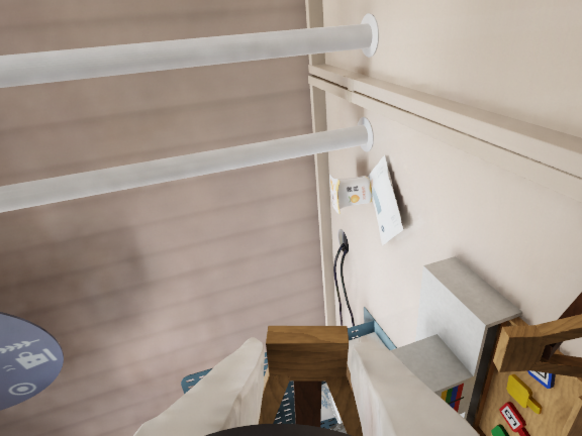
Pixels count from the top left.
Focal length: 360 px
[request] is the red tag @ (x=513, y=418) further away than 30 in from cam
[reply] no
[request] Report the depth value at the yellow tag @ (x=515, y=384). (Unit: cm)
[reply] 36.8 cm
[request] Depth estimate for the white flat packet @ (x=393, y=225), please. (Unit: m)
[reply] 0.542 m
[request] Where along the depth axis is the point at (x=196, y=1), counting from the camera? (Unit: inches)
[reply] 24.7 in
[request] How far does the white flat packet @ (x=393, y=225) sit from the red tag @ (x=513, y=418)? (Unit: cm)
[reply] 27.6 cm
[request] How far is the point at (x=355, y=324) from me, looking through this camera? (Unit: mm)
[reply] 890 mm
